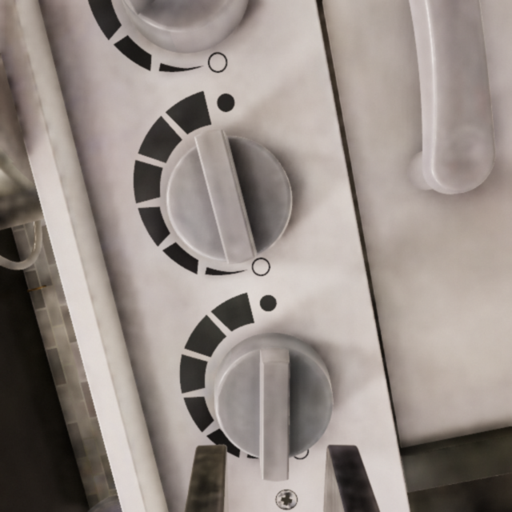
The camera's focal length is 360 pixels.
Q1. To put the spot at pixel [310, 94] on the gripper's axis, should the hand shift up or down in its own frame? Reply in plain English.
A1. The gripper should go up.

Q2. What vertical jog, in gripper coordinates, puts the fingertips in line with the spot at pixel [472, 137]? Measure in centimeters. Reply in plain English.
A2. Move 8.2 cm up.

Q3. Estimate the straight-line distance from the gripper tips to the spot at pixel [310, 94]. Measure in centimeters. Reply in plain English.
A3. Looks like 11.6 cm.

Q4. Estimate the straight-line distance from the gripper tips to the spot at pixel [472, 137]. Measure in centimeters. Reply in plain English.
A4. Looks like 10.6 cm.

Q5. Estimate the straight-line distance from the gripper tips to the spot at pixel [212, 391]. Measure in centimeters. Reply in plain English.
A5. Looks like 5.0 cm.

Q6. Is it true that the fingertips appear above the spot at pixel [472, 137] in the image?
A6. No.

